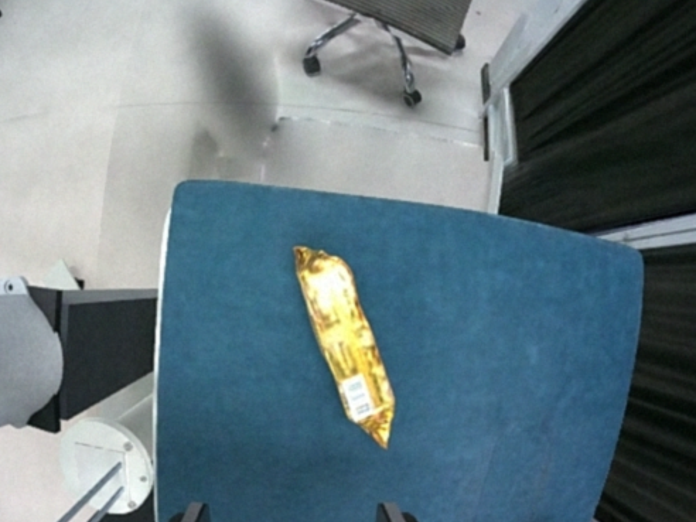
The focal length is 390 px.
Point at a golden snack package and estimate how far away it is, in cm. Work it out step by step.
Pixel: (330, 328)
Opposite edges: (322, 354), (373, 337)
Size in the image = sqrt((373 - 322)^2 + (354 - 337)^2) = 54 px
True size: about 4.5 cm
Distance from the camera = focal length * true size / size in the image = 390 * 4.5 / 54 = 32.5 cm
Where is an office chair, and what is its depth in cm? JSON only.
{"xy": [439, 9], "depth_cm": 62.9}
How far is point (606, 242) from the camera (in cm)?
37.5
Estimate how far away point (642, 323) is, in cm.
42.0
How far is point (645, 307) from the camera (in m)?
0.415
